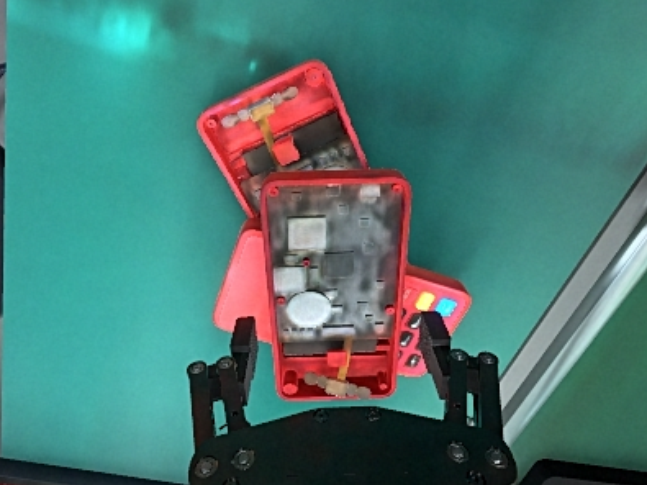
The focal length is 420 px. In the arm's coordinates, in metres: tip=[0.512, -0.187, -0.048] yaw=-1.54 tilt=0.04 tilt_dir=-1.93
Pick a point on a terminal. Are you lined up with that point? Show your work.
Terminal: pixel (359, 228)
Going straight down, the gripper lands at: (334, 303)
Gap right in the picture ≈ 0.011 m
Gap up in the picture ≈ 0.040 m
Picture right, in the arm's axes = (cos(yaw), sin(yaw)) = (cos(-1.54), sin(-1.54)) = (0.031, -1.000)
Picture up, in the arm's axes = (-sin(yaw), cos(yaw)) = (1.000, 0.031)
Move = gap right * picture right + gap up * picture up = 0.011 * (0.031, -1.000) + 0.040 * (1.000, 0.031) = (0.040, -0.010) m
New position = tip + move = (0.512, -0.187) + (0.040, -0.010) = (0.552, -0.197) m
Length of the move = sqrt(0.040^2 + (-0.010)^2) = 0.041 m
Lined up (within 0.02 m)? 0.041 >= 0.02, so no
